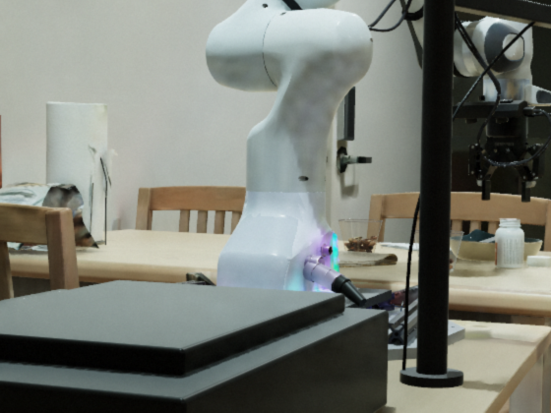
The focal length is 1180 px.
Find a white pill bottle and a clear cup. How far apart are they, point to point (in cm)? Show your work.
White pill bottle: at (510, 245), depth ≈ 207.1 cm
Clear cup: at (364, 234), depth ≈ 226.3 cm
Difference across the image ≈ 24.8 cm
Depth difference = 226.3 - 207.1 = 19.2 cm
Total distance = √(difference across the image² + depth difference²) = √(24.8² + 19.2²) = 31.4 cm
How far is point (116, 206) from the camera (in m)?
3.07
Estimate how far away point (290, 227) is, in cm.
155.3
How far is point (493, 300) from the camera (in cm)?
176.6
